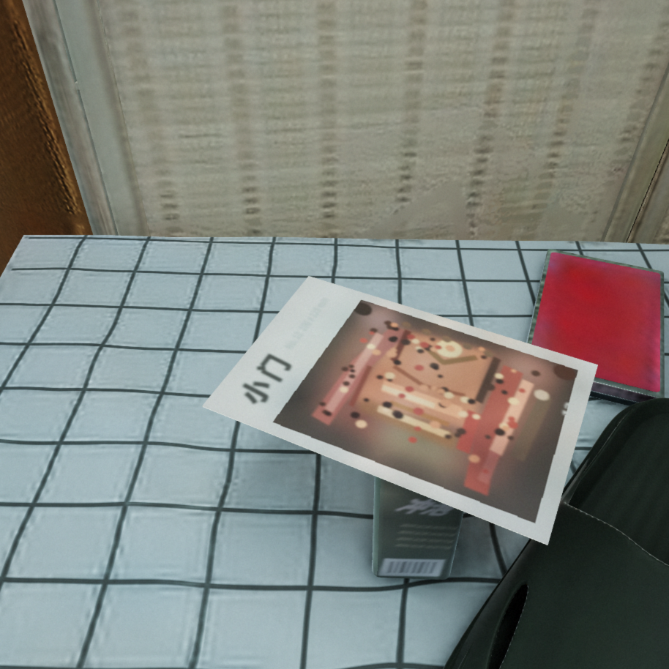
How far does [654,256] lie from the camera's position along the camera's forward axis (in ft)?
1.52

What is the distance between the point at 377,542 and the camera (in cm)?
26.4

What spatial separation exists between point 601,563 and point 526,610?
0.110 ft

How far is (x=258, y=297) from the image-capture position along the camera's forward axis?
42.8 centimetres

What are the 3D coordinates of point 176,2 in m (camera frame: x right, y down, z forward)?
(-0.103, -0.215, 0.415)

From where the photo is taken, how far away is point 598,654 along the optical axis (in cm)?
20.9

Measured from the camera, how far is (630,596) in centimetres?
21.6

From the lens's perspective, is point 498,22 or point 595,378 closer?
point 595,378

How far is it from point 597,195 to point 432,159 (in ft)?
0.56

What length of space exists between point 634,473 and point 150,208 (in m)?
0.40

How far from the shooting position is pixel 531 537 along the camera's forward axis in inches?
8.14

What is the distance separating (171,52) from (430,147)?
0.675ft

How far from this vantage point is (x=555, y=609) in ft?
0.75

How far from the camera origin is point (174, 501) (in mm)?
313

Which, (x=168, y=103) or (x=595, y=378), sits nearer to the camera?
(x=595, y=378)

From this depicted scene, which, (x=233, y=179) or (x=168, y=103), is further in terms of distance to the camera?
(x=233, y=179)

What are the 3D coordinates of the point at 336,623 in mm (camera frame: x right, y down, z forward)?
(1, 127, 273)
